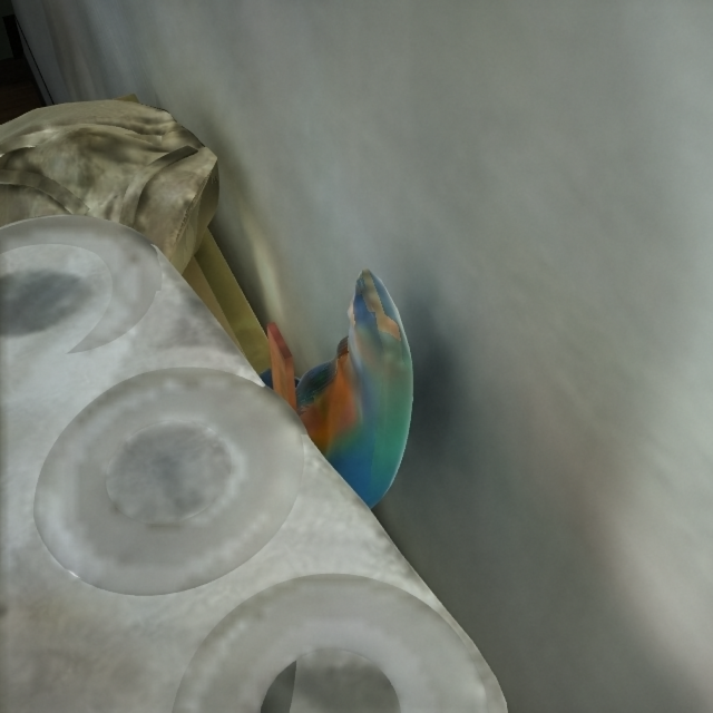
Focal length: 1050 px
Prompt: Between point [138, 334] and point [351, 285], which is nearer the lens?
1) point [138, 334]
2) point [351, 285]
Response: 1

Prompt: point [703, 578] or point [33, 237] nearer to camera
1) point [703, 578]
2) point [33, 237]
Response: 1

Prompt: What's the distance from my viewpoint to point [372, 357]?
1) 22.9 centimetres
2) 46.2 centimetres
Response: 2

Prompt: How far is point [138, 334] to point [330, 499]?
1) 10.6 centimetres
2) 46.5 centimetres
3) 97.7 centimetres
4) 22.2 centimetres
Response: 1

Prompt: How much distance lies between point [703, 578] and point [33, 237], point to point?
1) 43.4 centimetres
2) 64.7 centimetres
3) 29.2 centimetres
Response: 3

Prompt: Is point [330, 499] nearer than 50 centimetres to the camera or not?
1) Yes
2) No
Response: 1

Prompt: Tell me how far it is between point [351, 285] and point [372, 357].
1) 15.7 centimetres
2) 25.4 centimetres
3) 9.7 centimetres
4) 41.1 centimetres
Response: 1

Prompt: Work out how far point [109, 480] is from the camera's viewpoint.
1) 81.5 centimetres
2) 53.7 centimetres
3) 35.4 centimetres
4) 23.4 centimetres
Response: 3

